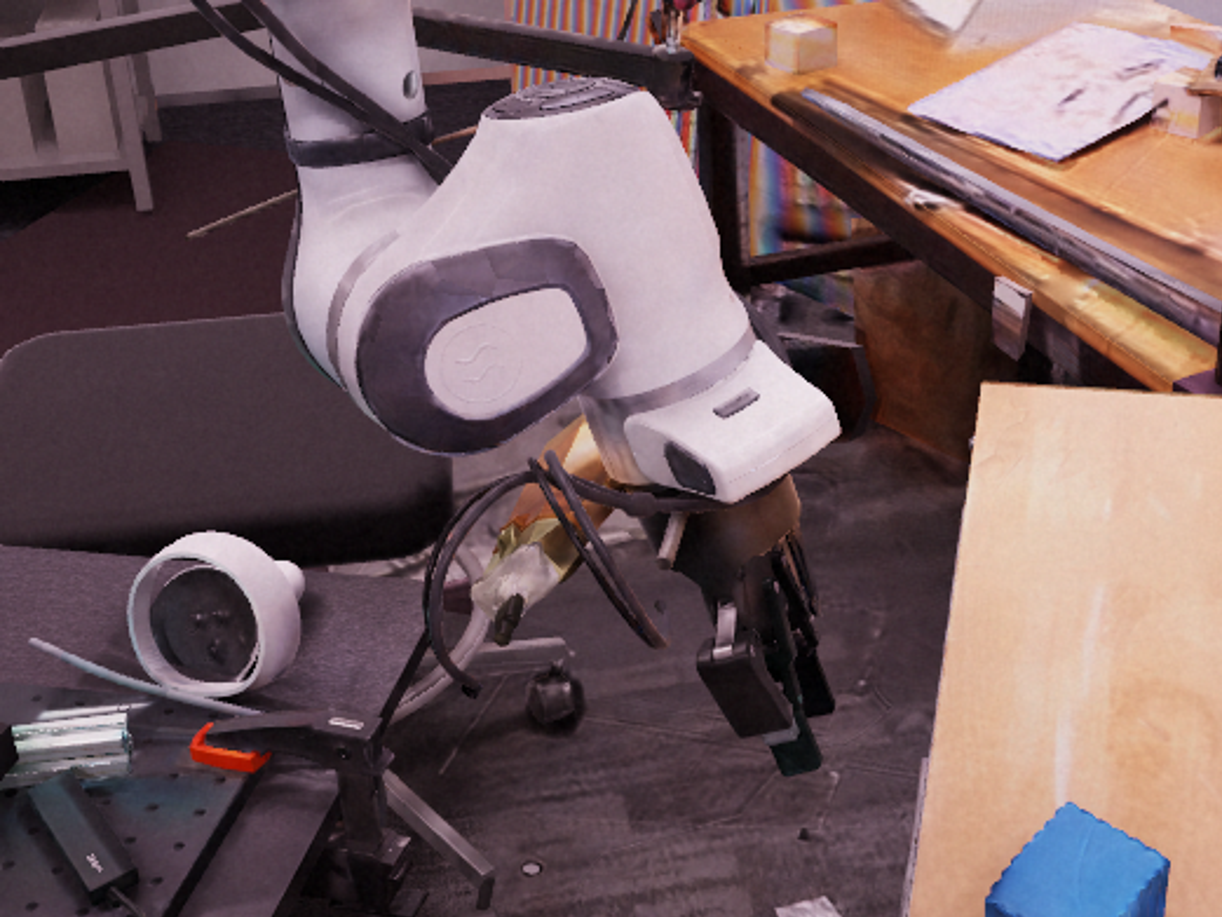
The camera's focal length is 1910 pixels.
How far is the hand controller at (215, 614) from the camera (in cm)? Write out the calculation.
Physical size ~ 9.6 cm
Endpoints: (129, 607), (299, 622)
Apparent size = sqrt((299 - 129)**2 + (622 - 607)**2) = 171 px
Depth = focal length * physical size / apparent size = 1910 * 9.6 / 171 = 107.2 cm
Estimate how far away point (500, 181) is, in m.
0.794
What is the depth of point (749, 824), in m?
2.113
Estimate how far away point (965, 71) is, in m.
2.106
